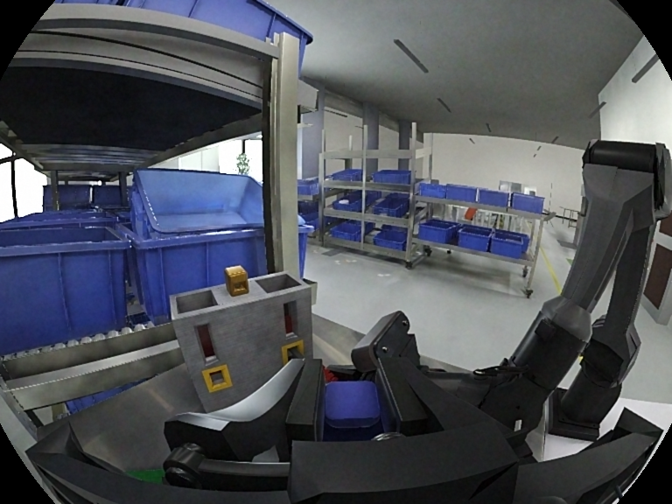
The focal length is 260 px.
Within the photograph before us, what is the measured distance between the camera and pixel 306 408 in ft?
0.221

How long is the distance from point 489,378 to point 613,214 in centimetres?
18.3

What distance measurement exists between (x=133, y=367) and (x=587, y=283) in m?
0.566

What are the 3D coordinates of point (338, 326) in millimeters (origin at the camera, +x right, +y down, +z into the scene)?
(4, 150, 507)

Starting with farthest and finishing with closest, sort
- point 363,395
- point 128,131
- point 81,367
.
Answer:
point 128,131 > point 81,367 > point 363,395

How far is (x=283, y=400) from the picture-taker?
6.6 cm

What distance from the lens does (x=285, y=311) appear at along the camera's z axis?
374mm

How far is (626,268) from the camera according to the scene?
6.60 inches

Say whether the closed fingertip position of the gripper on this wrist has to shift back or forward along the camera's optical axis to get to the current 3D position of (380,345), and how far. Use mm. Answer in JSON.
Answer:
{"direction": "forward", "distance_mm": 98}

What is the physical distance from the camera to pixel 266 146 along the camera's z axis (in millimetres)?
480

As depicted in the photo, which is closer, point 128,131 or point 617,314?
point 617,314

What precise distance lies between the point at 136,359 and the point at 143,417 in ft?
0.332

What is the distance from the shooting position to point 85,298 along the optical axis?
0.997 feet

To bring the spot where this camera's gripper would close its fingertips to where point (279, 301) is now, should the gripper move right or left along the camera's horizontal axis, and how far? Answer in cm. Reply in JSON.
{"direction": "left", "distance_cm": 7.3}

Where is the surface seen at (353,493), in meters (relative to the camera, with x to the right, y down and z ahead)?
(0.001, 0.017, 0.012)

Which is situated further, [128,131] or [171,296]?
[128,131]

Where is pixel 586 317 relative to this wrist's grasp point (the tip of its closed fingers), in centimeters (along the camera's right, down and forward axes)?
(19.3, -0.4, 2.7)

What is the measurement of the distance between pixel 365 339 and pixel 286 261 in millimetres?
344

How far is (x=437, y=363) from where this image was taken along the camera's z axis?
0.391m

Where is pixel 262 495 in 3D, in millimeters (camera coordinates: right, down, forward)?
(-8, 27, 19)

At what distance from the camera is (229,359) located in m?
0.275

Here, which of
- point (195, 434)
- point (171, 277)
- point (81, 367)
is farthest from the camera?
point (171, 277)

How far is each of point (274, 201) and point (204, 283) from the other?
22.4 cm

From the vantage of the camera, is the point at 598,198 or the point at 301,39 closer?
the point at 598,198

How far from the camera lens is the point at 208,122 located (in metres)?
0.658

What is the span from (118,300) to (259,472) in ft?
1.718

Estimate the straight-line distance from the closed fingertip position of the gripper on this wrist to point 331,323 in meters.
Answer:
0.424
